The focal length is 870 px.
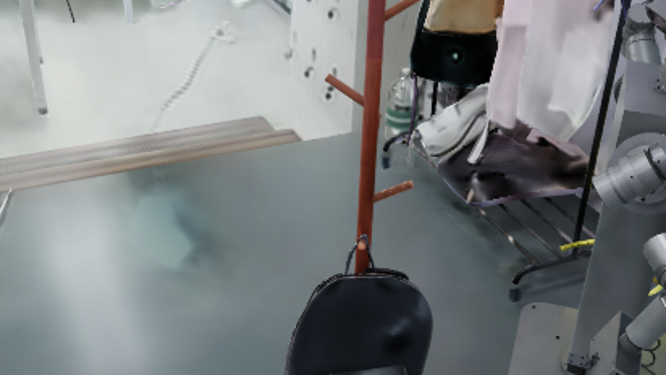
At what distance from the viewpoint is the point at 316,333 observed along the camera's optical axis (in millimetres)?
1801

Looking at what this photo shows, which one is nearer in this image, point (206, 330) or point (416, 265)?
point (206, 330)

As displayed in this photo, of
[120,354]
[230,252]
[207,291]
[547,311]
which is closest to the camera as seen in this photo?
[547,311]

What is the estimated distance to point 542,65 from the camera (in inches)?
112.93

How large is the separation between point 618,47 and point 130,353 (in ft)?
5.868

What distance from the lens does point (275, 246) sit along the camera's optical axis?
3266 mm

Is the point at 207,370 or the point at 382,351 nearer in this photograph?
the point at 382,351

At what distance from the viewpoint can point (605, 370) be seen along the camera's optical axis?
50.39 inches

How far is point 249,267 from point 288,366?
1.295 m

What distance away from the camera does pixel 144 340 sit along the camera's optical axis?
2788 millimetres

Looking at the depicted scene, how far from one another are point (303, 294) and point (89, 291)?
734mm

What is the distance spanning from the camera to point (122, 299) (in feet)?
9.719

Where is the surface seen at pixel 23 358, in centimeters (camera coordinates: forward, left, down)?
(269.9, 96.1, 52.9)

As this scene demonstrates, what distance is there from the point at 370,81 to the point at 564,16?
1.333 metres

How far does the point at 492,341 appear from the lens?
283.3 centimetres

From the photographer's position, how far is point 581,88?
9.384 ft

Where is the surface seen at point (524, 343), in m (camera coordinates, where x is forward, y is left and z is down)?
(2.390, -0.530, 0.431)
